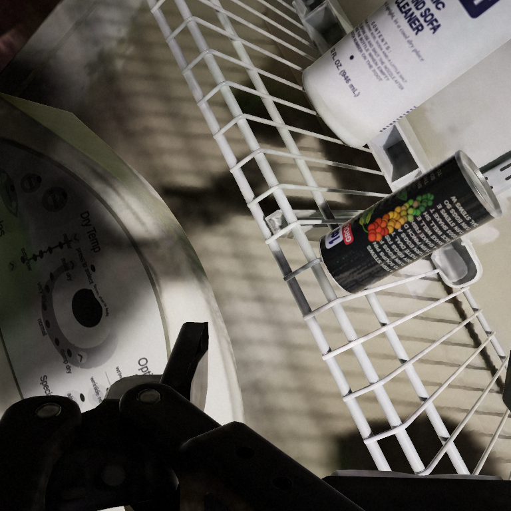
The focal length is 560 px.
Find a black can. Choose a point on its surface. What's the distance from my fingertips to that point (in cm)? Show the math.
Where the fingertips would meet: pixel (352, 338), depth ≈ 17.0 cm
Black can: pixel (384, 242), depth ≈ 29.7 cm
Ahead = object depth − fingertip depth = 29.7 − 17.0 = 12.7 cm
Right of the fingertips ≈ 3.9 cm
Down from the fingertips ≈ -3.2 cm
Distance = √(ahead² + right² + down²) = √(12.7² + 3.9² + (-3.2)²) = 13.7 cm
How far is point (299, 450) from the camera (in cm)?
70.9
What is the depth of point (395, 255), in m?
0.299
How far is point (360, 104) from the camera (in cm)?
43.2
